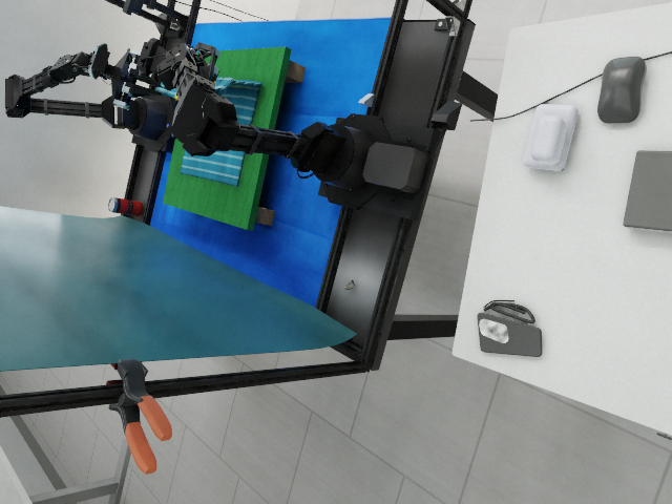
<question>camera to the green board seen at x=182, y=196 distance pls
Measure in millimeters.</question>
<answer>1559 millimeters.</answer>
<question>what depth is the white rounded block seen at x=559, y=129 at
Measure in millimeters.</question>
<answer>883 millimeters.</answer>
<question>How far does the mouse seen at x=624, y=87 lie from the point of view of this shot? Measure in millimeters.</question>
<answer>852 millimeters.</answer>
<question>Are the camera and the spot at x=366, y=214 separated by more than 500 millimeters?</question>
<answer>Yes.</answer>
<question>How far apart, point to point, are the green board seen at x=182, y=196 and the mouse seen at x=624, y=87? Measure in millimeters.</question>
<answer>1155 millimeters.</answer>
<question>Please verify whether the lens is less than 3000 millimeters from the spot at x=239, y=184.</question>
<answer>Yes.</answer>
